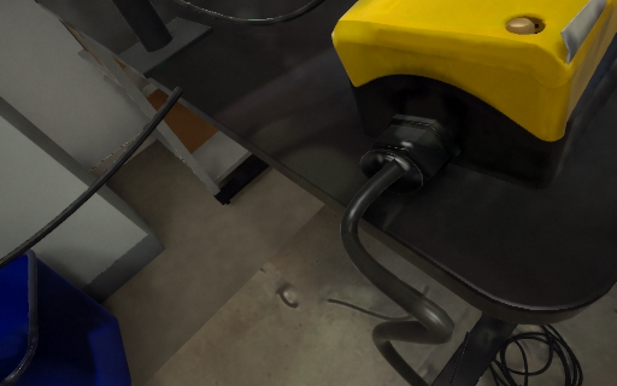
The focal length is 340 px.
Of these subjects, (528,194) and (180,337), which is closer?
(528,194)

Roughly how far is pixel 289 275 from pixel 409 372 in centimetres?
92.9

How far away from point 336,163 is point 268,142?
4.5 centimetres

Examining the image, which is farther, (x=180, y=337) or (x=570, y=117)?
(x=180, y=337)

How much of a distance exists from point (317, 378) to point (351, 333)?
0.453ft

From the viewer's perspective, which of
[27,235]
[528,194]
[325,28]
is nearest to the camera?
[528,194]

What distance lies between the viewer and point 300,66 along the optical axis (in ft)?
0.72

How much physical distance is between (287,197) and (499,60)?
46.69 inches

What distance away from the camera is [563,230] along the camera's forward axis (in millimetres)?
106

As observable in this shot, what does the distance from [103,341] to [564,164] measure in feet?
3.88

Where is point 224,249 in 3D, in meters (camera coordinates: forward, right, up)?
(1.199, -0.299, -0.200)

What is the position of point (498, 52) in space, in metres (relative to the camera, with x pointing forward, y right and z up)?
(0.087, 0.049, 0.036)

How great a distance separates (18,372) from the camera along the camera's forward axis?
0.68 meters

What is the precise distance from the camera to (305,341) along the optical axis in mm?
914

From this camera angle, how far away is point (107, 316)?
1093 millimetres

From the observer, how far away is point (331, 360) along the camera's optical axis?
0.87 m

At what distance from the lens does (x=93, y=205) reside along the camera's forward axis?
1.04m

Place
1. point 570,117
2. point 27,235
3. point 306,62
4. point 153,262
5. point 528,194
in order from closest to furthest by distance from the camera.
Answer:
point 570,117 < point 528,194 < point 306,62 < point 27,235 < point 153,262

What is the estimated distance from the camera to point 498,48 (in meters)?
0.09

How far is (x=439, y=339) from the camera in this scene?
3.11 inches

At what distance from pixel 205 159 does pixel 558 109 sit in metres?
1.40

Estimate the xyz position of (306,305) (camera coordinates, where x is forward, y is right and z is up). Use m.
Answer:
(0.977, -0.005, -0.327)

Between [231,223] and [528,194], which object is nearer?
[528,194]
